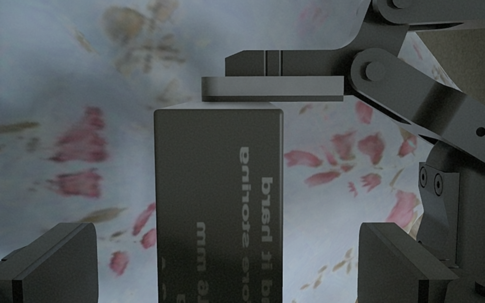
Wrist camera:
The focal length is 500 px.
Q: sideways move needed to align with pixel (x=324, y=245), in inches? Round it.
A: right 2 in
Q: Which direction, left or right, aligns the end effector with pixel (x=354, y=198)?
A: right
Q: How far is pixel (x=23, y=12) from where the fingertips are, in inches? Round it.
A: approximately 6 in
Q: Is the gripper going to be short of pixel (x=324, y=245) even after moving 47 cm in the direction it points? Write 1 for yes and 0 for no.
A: 0
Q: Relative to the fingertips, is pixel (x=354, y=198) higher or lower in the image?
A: higher
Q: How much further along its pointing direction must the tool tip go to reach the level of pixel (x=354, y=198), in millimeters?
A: approximately 208 mm
